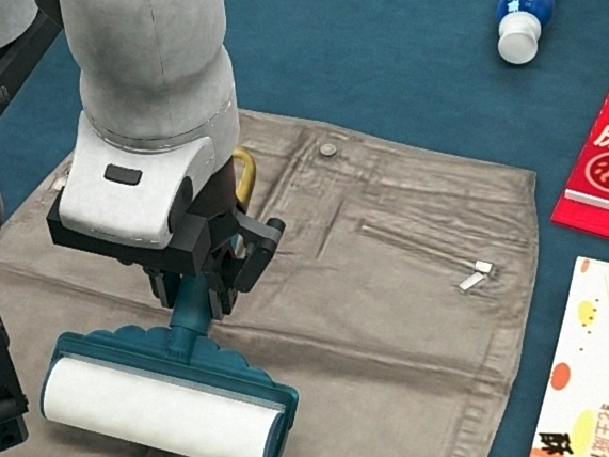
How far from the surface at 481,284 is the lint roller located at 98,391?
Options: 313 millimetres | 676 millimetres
313 millimetres
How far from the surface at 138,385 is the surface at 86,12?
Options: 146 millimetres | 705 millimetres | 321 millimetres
321 millimetres
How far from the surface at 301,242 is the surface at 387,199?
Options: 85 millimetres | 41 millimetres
85 millimetres
